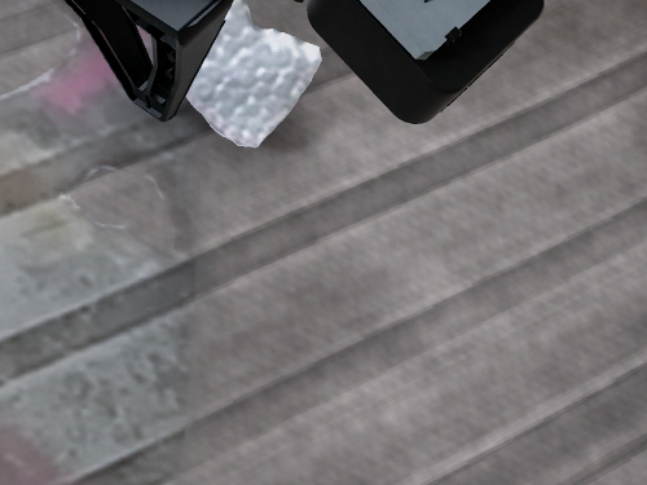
In this image, the depth of the point at (303, 252) is roughly 59.4 cm.
The point at (343, 8) lies at roughly 48.6 cm from the camera.
Relative to the camera, the point at (590, 442) sits at a depth of 58.8 cm.
The photo places the point at (136, 466) at a depth of 54.0 cm.
distance from the point at (590, 442) to the point at (303, 252) is roughly 9.8 cm
